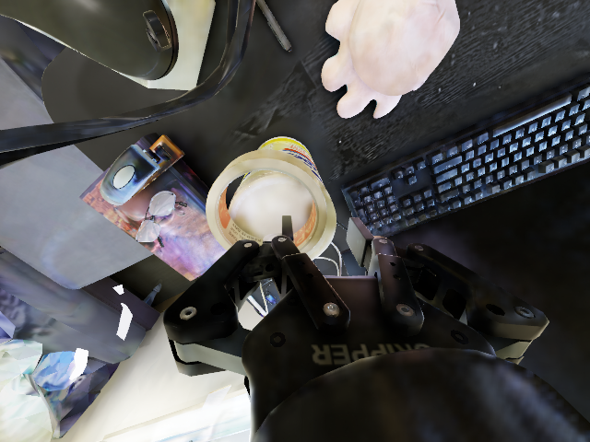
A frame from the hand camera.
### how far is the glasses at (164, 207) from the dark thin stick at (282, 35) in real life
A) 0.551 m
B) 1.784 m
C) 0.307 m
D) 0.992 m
C) 0.307 m

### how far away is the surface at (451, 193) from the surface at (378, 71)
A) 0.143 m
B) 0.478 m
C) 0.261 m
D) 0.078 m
C) 0.261 m

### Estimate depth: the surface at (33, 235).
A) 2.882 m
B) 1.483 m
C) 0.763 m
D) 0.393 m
C) 0.763 m

